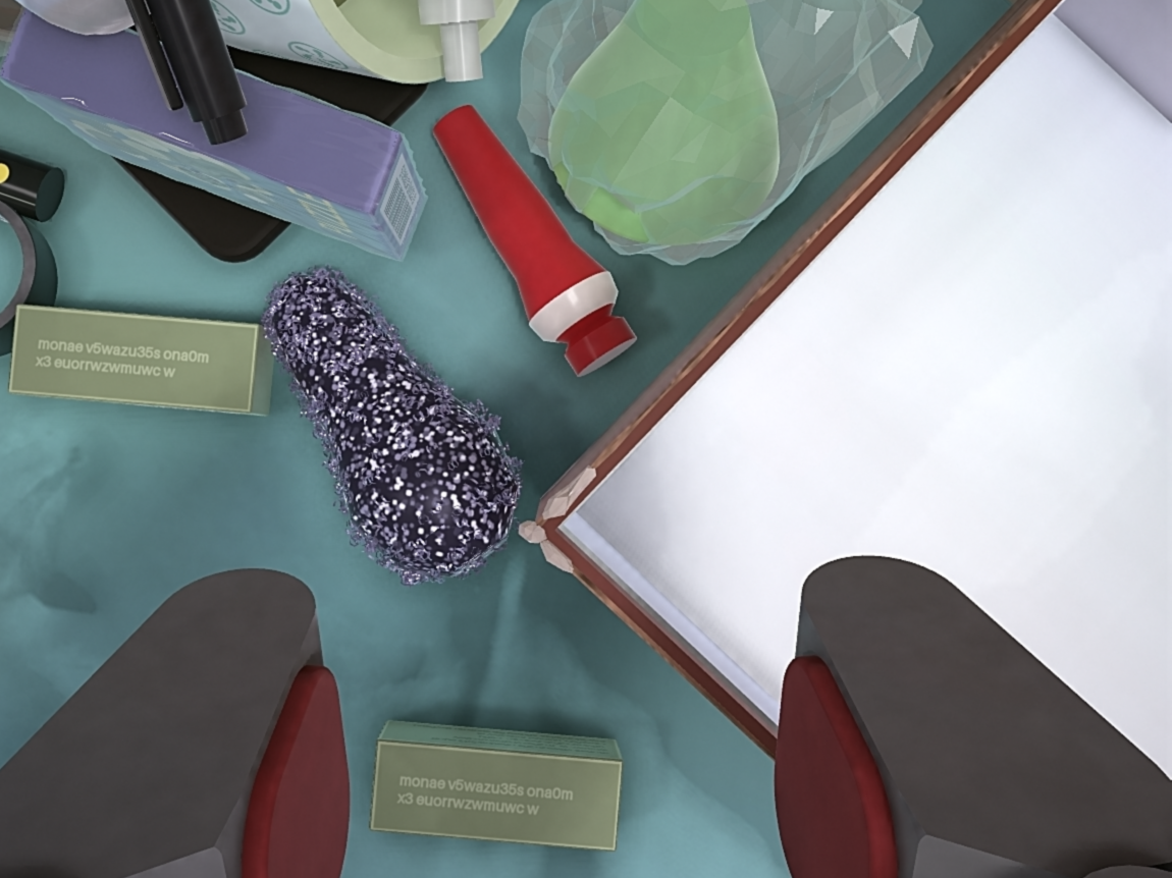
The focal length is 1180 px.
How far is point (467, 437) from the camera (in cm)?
26.4
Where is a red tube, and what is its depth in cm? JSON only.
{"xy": [545, 251], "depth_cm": 28.0}
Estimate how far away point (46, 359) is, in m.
0.278
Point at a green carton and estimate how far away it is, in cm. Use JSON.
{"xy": [180, 380], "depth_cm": 27.7}
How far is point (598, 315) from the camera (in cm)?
28.0
